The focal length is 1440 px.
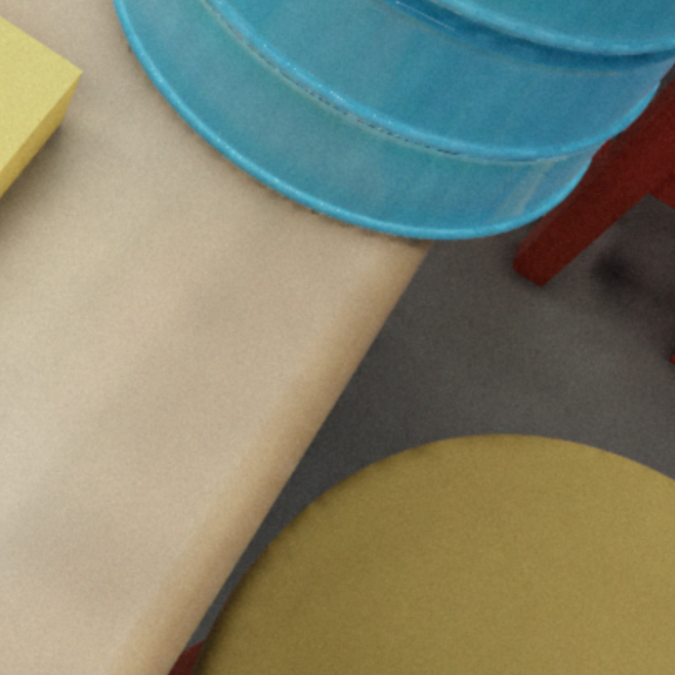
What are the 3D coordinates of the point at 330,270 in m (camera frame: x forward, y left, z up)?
(0.170, 0.001, 0.008)

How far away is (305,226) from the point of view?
0.565ft

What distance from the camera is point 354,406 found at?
4.717 ft

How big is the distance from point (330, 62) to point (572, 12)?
0.089 ft

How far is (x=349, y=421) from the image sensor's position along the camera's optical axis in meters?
1.426

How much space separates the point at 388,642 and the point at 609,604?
0.102 metres

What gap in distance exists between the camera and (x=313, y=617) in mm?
522

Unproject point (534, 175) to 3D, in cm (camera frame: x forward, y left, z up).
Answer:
(17.5, -2.4, 2.0)

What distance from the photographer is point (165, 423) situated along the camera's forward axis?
0.150 metres

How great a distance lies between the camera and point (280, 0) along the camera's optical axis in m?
0.154

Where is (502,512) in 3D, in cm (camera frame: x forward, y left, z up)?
(57.9, -6.6, -6.9)

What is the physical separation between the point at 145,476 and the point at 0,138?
3.8 centimetres

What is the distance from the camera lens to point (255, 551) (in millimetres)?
1313

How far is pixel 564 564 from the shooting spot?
1.898 feet

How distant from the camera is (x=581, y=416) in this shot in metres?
1.552
